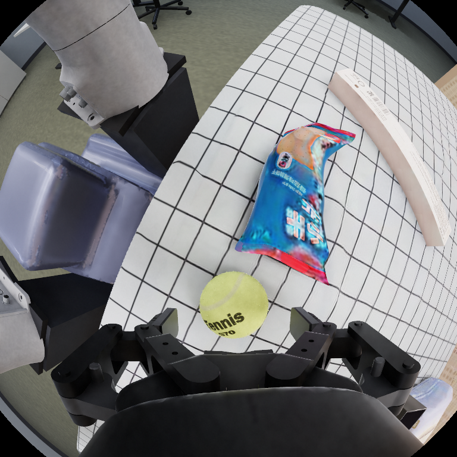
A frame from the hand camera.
Relative to my fingers, the spot at pixel column 351, row 289 is on my right.
Relative to where the jaws point in the wrist view, the blue snack bag @ column 288, row 192 is 105mm up.
Relative to where the gripper currently aims, the long white box @ column 354, row 91 lies 177mm right and 270mm up.
Lining up the fingers on the yellow tennis ball @ column 240, row 294 means moving them 5mm right and 15mm up.
The TCP reaches the spot at pixel column 375, row 90 after a tool-frame translation of 274mm right, 338mm up and 81mm forward.
You point straight at the spot at pixel column 228, row 118 after moving 4mm left and 220mm up.
